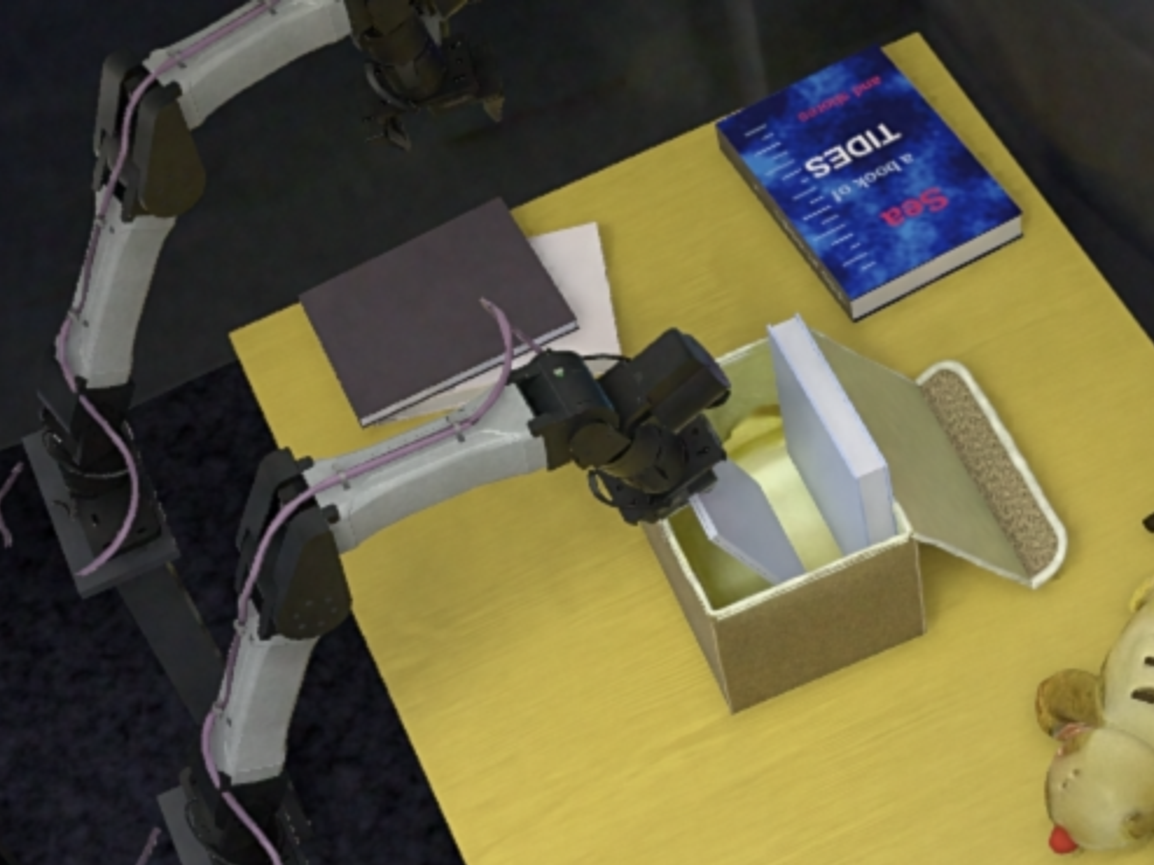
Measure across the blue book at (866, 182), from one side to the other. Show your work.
Real size ≈ 20.3 cm
Opposite edges: (791, 240), (946, 121)
Size in pixels = √((946 − 791)² + (240 − 121)²) = 195 px
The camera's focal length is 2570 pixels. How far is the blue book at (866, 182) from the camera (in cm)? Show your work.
Distance = focal length × real size ÷ size in pixels = 2570 × 20.3 ÷ 195 = 267.5 cm
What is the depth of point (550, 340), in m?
2.543
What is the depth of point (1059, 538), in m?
2.326
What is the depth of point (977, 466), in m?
2.406
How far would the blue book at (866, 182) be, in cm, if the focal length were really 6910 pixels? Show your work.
Distance = focal length × real size ÷ size in pixels = 6910 × 20.3 ÷ 195 = 719.3 cm
